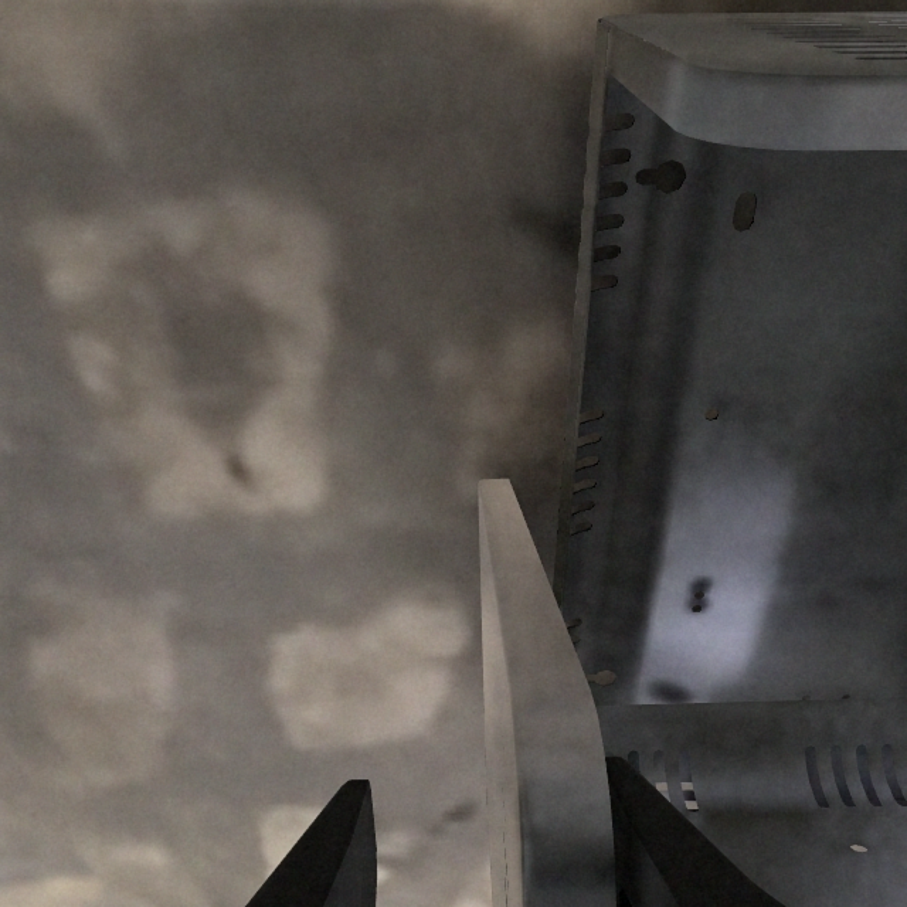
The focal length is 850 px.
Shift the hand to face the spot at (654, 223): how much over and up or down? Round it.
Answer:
0.05 m to the right and 0.06 m up, then it's aligned.
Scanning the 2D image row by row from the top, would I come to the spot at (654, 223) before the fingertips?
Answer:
Yes.
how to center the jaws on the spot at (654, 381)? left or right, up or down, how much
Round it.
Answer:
0.05 m to the right and 0.01 m up should do it.
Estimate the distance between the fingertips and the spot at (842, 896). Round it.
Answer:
About 0.17 m from the spot at (842, 896).
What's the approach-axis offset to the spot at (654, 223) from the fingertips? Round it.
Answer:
That'd be 0.14 m.
